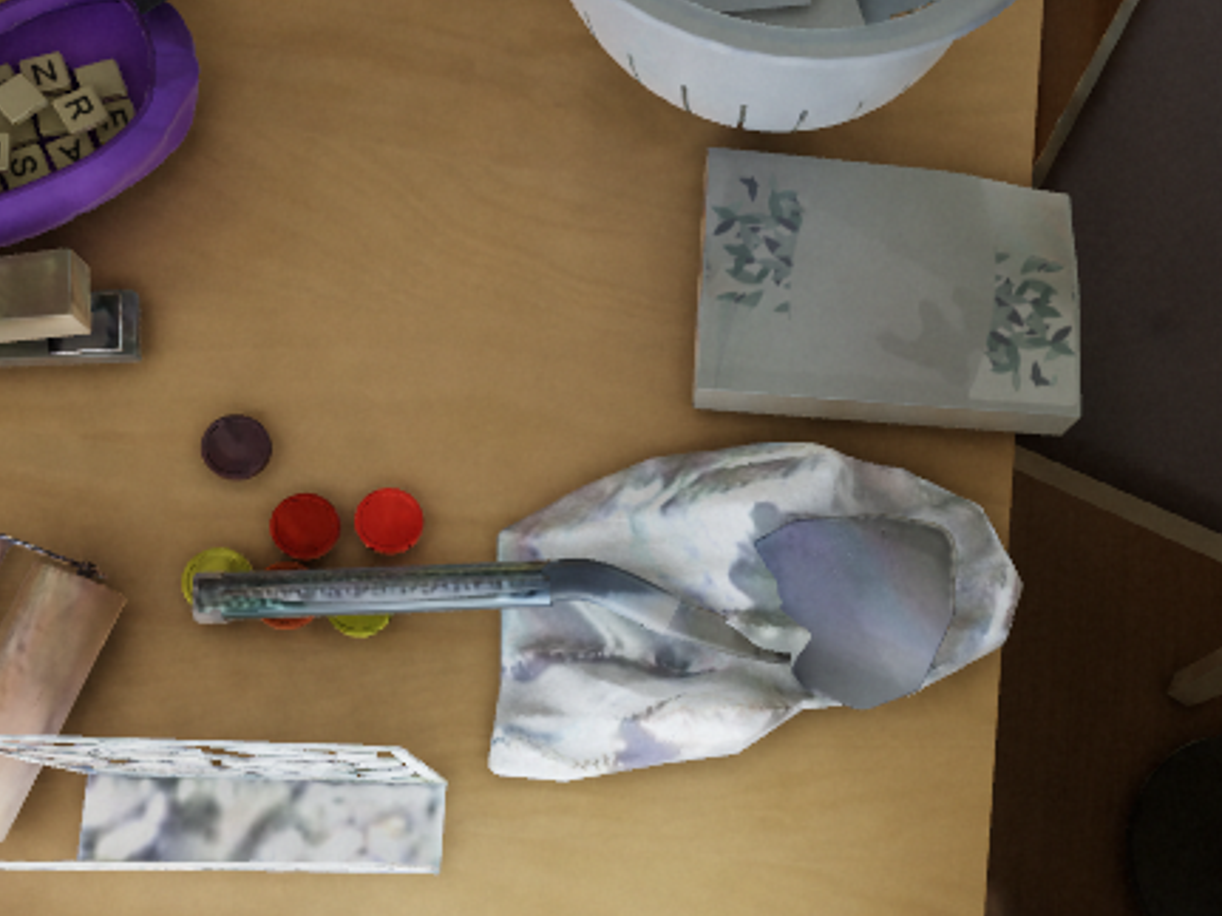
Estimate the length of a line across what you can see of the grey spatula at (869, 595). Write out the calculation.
Real size ≈ 8.5 cm
Edge pixels: (847, 516), (899, 696)
Apparent size = √((899 − 847)² + (696 − 516)²) = 187 px
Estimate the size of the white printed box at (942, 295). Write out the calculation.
Real size ≈ 19.1 cm
Edge pixels: (700, 277), (1080, 306)
Apparent size = √((1080 − 700)² + (306 − 277)²) = 381 px
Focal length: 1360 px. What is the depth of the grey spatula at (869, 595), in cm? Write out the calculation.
Distance from the camera = focal length × real size ÷ apparent size = 1360 × 8.5 ÷ 187 = 61.8 cm
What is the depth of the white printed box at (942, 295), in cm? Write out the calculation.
Distance from the camera = focal length × real size ÷ apparent size = 1360 × 19.1 ÷ 381 = 68.2 cm
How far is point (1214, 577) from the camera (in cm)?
150.3
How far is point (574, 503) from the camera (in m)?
0.648
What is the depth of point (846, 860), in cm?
63.8
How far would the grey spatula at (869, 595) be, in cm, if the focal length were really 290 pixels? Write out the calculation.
Distance from the camera = focal length × real size ÷ apparent size = 290 × 8.5 ÷ 187 = 13.2 cm
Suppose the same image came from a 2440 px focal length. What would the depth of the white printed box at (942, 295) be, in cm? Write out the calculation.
Distance from the camera = focal length × real size ÷ apparent size = 2440 × 19.1 ÷ 381 = 122.3 cm
